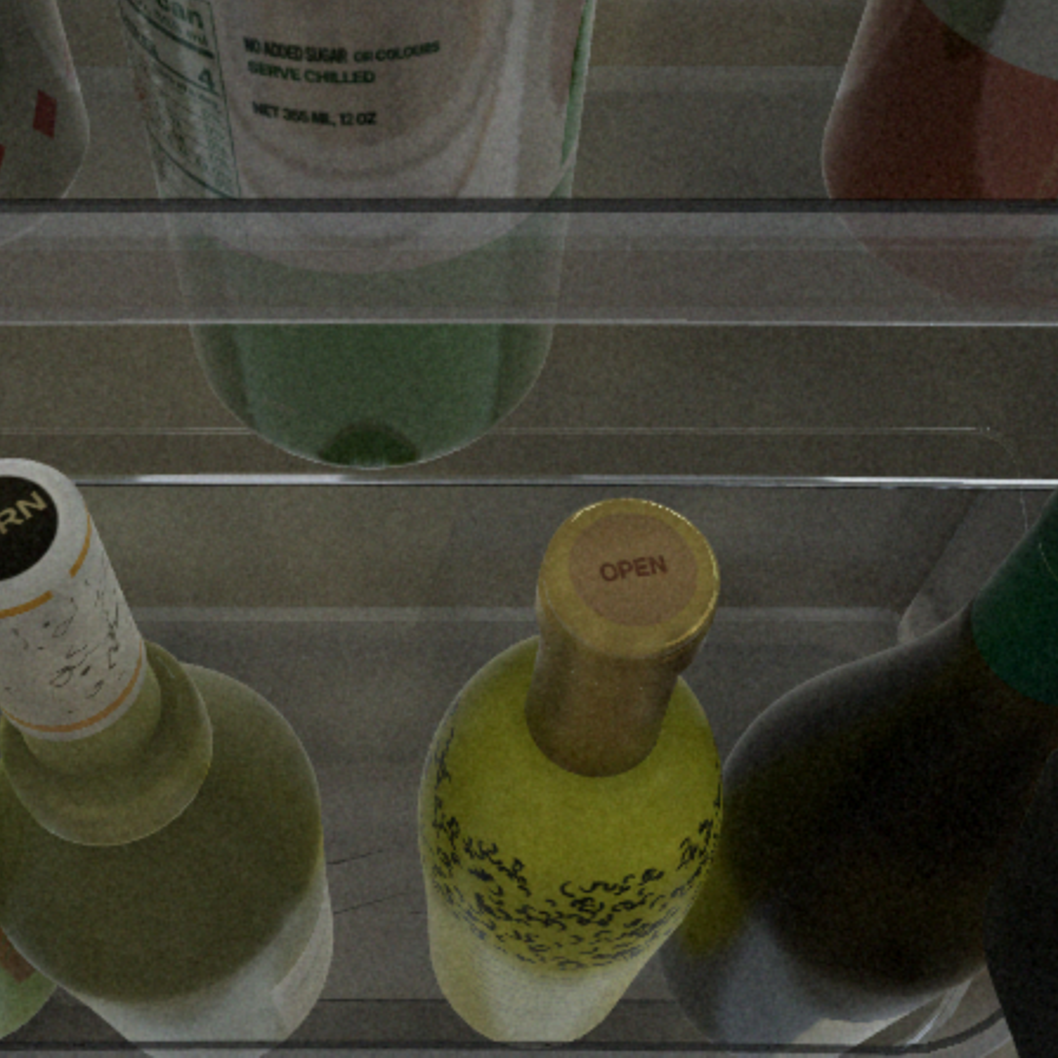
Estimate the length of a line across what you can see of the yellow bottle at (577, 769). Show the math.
Physical size ≈ 6.5 cm
Edges: (423, 769), (720, 769)
Apparent size = 720 - 423 = 297 px
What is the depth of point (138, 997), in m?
0.313
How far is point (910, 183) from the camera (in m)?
0.237
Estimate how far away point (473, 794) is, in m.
0.280
